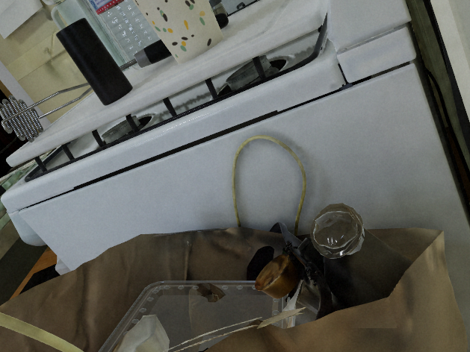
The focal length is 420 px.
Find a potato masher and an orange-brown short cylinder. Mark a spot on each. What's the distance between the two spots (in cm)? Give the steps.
Potato masher: at (22, 111), depth: about 50.8 cm
Orange-brown short cylinder: at (275, 286), depth: about 41.6 cm
Offset across the image: about 35.4 cm
Depth offset = 50.8 - 41.6 = 9.2 cm
Total distance = sqrt(offset across the image^2 + depth offset^2) = sqrt(35.4^2 + 9.2^2) = 36.6 cm
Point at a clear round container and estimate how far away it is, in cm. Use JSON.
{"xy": [336, 226], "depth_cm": 31.5}
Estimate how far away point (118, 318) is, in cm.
44.1
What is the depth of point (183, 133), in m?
0.447
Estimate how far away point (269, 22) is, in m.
0.418
